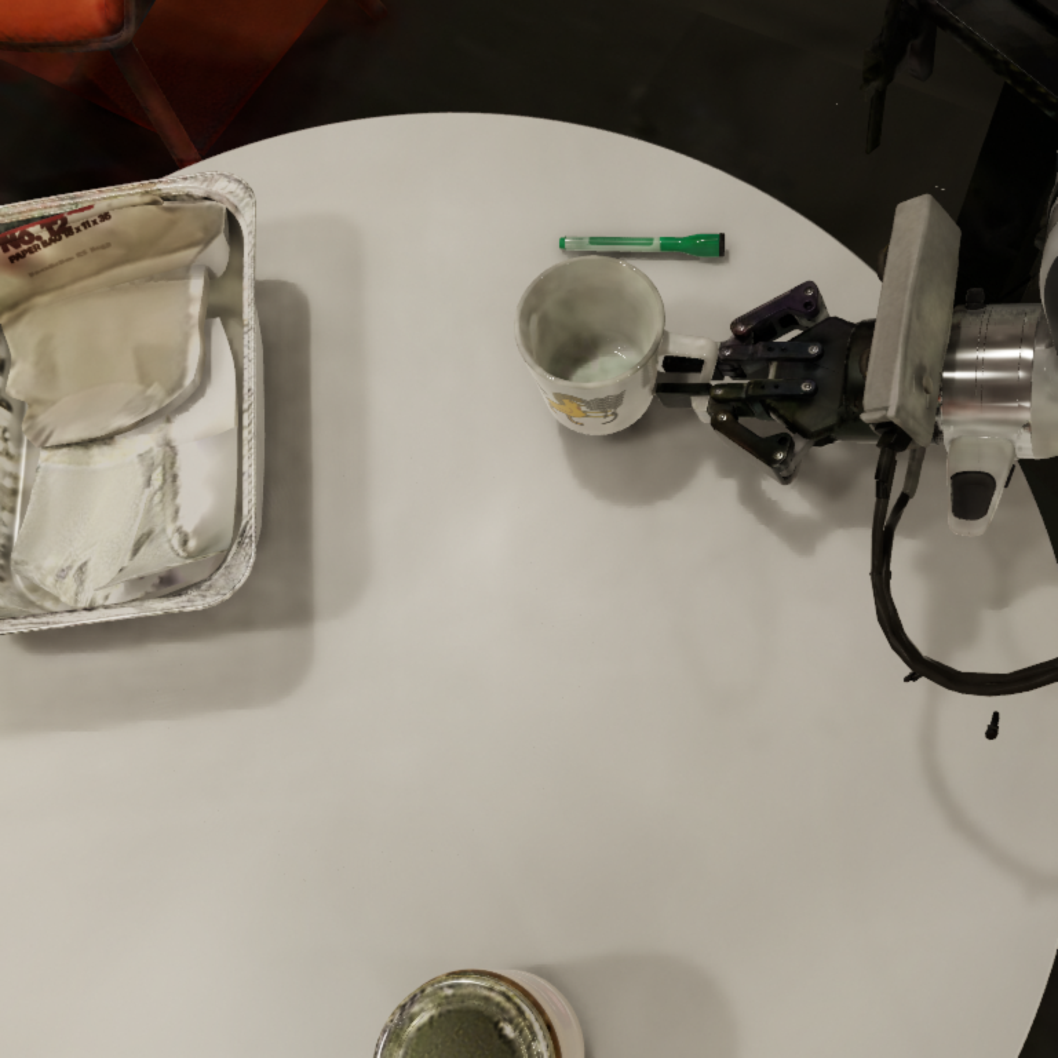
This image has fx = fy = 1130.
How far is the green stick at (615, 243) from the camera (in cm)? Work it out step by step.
Real span: about 7.5 cm
Endpoints: (559, 243), (659, 244)
Apparent span = sqrt((659 - 559)^2 + (244 - 243)^2) = 100 px
Distance = focal length * real span / apparent span = 1130 * 7.5 / 100 = 84.8 cm
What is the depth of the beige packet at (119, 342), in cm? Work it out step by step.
Real span: about 16.2 cm
Endpoints: (108, 201), (126, 432)
Apparent span = sqrt((126 - 108)^2 + (432 - 201)^2) = 232 px
Distance = focal length * real span / apparent span = 1130 * 16.2 / 232 = 78.9 cm
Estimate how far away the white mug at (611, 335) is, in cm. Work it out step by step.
Real span: about 11.0 cm
Endpoints: (570, 258), (648, 406)
Apparent span = sqrt((648 - 570)^2 + (406 - 258)^2) = 167 px
Distance = focal length * real span / apparent span = 1130 * 11.0 / 167 = 74.4 cm
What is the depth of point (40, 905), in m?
0.722
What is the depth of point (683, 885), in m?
0.675
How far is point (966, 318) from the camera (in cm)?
62.6
